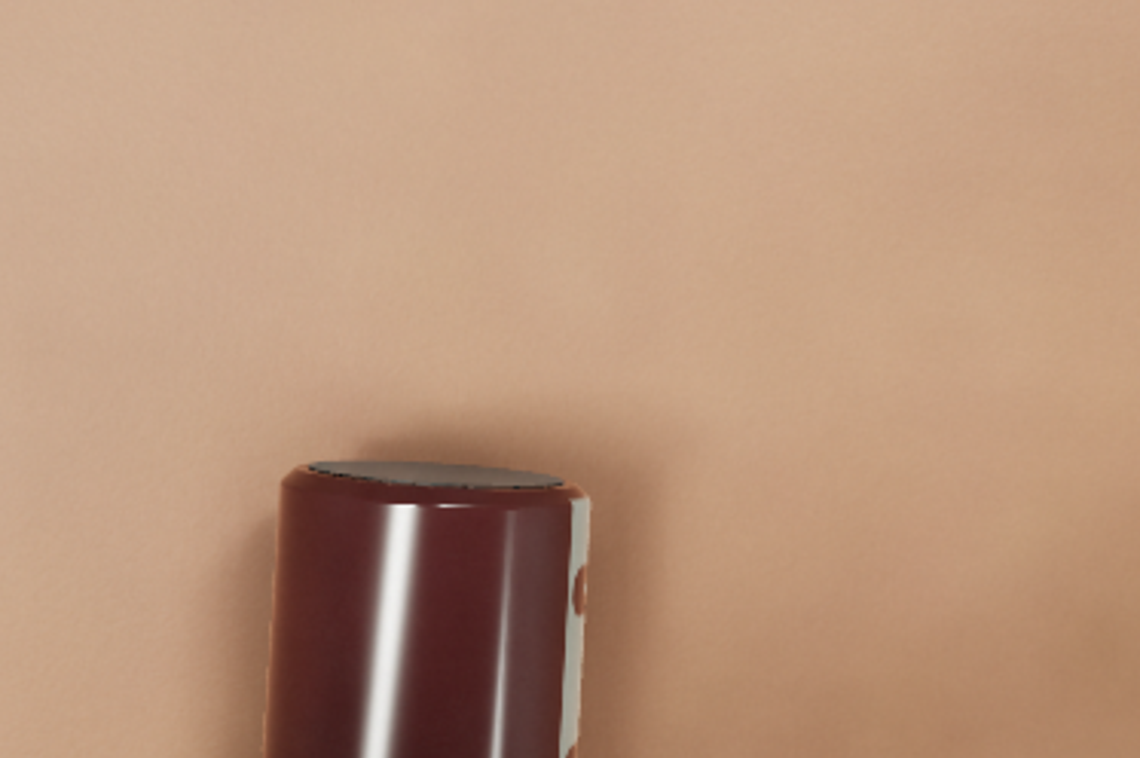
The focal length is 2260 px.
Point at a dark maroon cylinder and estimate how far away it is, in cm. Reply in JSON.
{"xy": [447, 713], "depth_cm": 20.2}
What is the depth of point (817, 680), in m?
0.231
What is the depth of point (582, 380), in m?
0.233
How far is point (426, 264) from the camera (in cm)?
23.5
